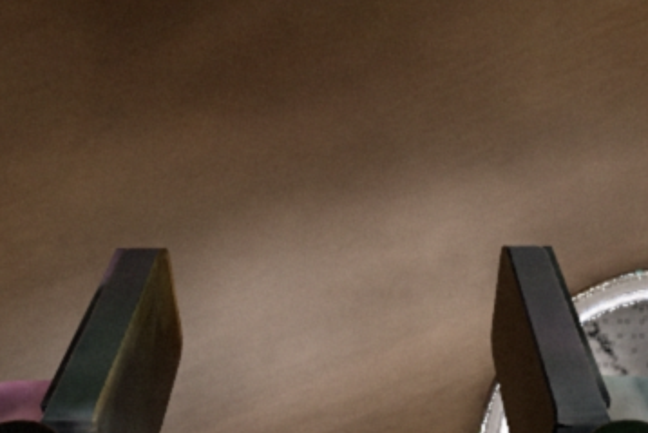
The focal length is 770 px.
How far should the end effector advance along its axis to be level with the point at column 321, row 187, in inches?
2.6
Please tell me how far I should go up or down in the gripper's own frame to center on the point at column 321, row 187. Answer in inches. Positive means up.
-0.7
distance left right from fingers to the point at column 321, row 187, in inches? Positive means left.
0.2
